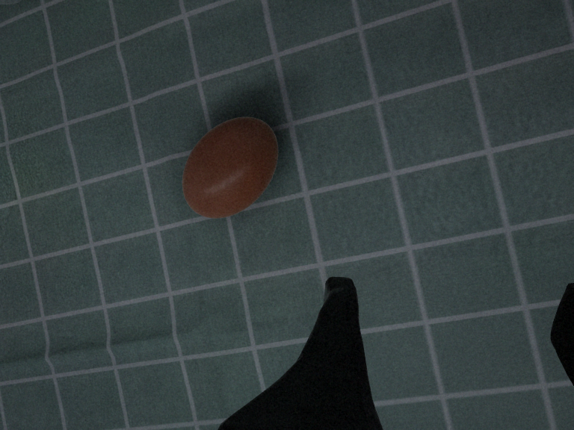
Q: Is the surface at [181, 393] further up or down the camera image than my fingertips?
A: Down
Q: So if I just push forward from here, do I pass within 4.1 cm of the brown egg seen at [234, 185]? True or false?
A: False
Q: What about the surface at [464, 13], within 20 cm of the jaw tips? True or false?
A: True
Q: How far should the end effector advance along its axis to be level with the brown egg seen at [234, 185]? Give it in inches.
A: 3.9
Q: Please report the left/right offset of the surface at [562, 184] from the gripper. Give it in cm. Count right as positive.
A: 8.4
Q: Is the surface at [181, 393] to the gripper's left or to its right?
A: left
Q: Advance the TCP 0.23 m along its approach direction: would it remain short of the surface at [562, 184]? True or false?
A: False
